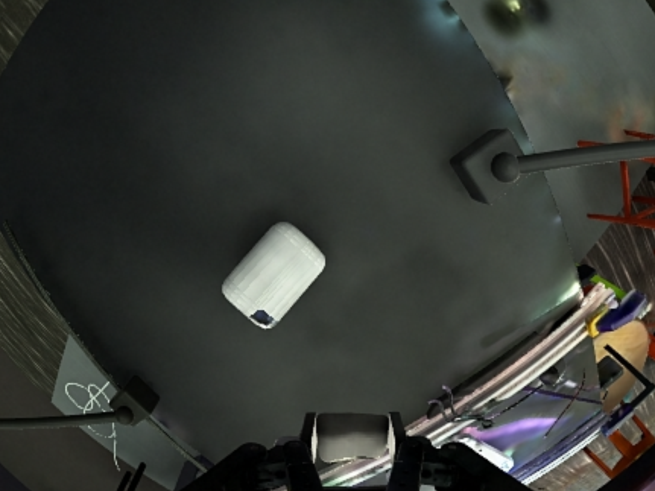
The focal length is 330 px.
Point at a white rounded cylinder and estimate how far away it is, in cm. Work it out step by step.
Position in the image: (257, 295)
Opposite edges: (241, 312), (306, 237)
Apparent size = sqrt((306 - 241)^2 + (312 - 237)^2) = 99 px
True size: about 7.8 cm
Depth = focal length * true size / apparent size = 330 * 7.8 / 99 = 26.0 cm
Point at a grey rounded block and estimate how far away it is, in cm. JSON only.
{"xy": [345, 430], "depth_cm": 17.0}
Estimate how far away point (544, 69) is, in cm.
94.6
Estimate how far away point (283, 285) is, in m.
0.251
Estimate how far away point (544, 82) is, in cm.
96.3
